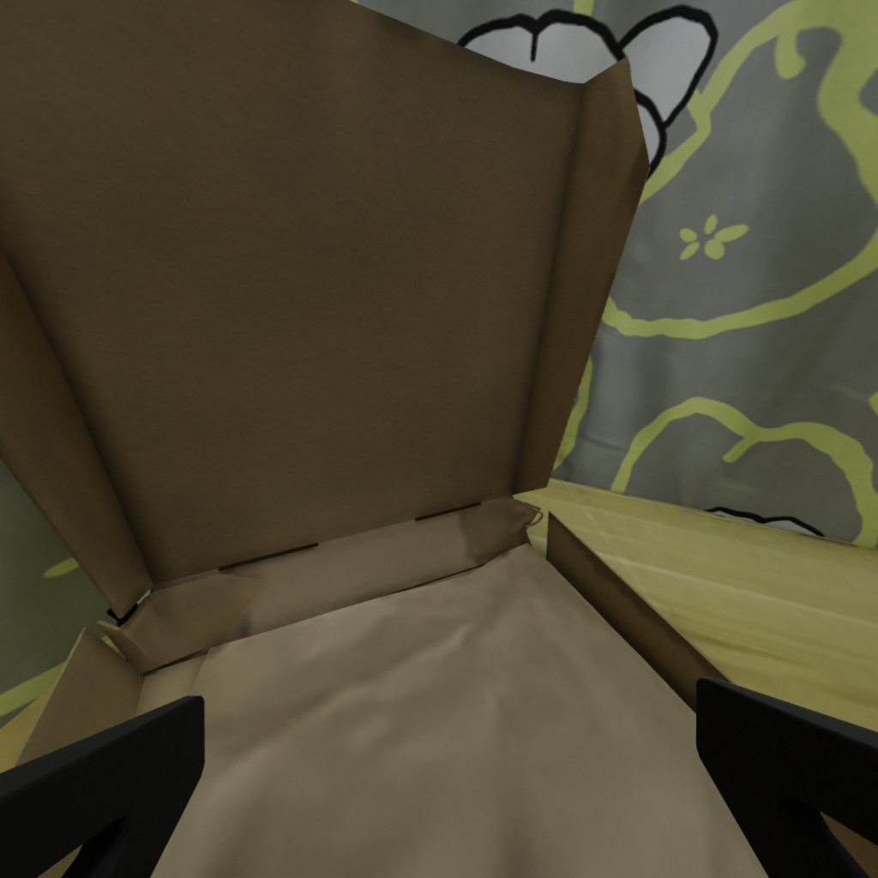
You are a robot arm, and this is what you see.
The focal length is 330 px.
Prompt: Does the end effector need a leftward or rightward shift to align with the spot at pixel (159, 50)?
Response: left

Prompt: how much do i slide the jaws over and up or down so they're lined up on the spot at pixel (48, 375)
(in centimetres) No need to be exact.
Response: left: 14 and up: 7

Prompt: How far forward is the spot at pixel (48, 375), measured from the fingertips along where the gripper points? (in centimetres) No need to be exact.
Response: 6

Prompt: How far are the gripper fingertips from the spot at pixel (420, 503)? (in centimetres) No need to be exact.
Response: 17

